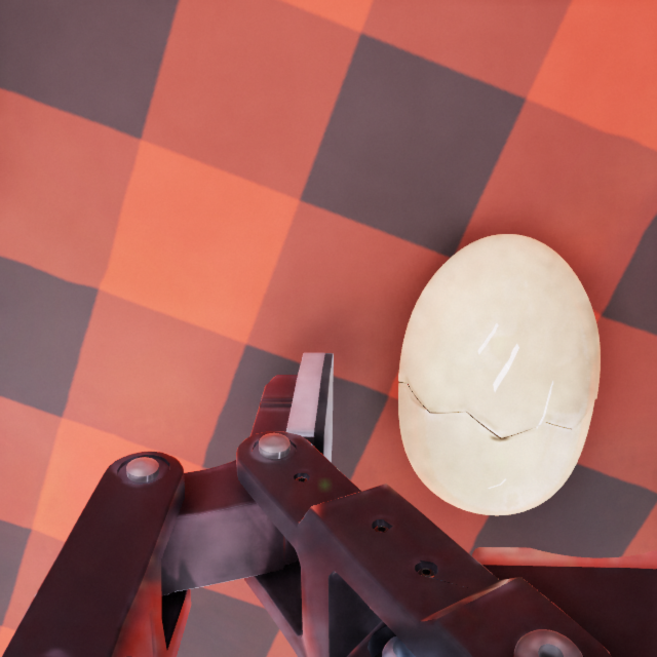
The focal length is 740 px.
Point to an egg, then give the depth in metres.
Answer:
(500, 315), 0.148 metres

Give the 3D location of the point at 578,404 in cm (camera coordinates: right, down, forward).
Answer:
(5.1, 1.6, 15.3)

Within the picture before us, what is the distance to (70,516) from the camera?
21.9 cm

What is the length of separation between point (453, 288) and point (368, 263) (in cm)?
3.6

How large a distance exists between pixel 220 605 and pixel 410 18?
0.569ft

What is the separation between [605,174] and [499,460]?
0.07 metres

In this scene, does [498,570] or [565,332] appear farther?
[565,332]

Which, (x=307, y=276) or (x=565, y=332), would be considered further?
(x=307, y=276)

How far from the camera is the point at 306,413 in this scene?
0.429 ft

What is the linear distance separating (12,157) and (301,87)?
73 millimetres

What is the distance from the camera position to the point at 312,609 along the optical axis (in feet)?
0.33

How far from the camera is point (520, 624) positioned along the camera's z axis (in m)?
0.07

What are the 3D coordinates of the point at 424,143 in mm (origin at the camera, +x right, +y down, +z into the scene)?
(23, -43, 175)

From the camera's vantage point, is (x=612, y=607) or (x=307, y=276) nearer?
(x=612, y=607)

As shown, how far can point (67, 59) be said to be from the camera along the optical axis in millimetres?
172

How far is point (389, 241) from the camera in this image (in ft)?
0.60

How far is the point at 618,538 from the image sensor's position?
0.694ft

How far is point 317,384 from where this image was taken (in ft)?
0.46
